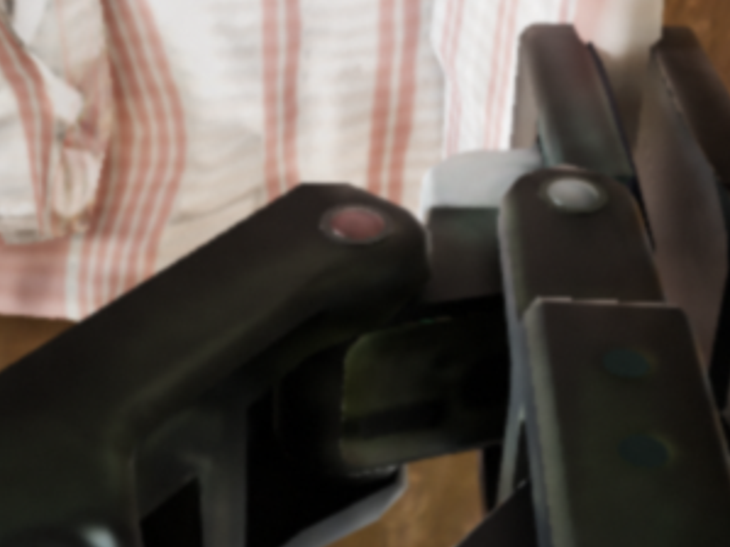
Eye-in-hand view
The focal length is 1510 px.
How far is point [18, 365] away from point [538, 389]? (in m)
Estimated: 0.035 metres.
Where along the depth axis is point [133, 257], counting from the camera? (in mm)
It's about 403 millimetres away.
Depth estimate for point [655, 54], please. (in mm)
157 millimetres.
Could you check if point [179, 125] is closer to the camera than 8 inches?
nope
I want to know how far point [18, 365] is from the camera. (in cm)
That's 10.1 centimetres.
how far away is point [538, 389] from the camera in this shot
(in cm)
I'd estimate 9.7 centimetres.
